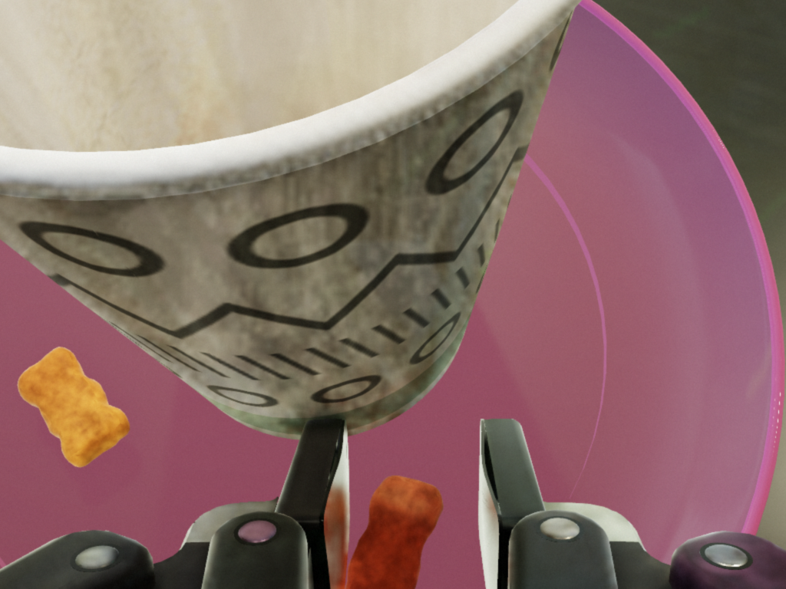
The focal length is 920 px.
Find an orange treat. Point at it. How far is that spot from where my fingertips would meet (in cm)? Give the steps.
Where the fingertips would meet: pixel (412, 475), depth ≈ 15.8 cm
Orange treat: pixel (63, 401), depth ≈ 16.8 cm
Ahead = object depth − fingertip depth = 16.8 − 15.8 = 1.0 cm
Right of the fingertips ≈ -6.4 cm
Down from the fingertips ≈ -1.1 cm
Total distance = √(ahead² + right² + down²) = √(1.0² + (-6.4)² + (-1.1)²) = 6.6 cm
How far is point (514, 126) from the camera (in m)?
0.092
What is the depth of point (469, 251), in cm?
11.5
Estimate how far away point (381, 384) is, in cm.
14.3
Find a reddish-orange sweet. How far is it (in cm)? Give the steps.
Pixel: (386, 556)
Edge pixels: (366, 529), (422, 548)
Apparent size = √((422 − 366)² + (548 − 529)²) = 59 px
Actual size ≈ 1.0 cm
Depth = focal length × actual size / apparent size = 920 × 1.0 / 59 = 15.6 cm
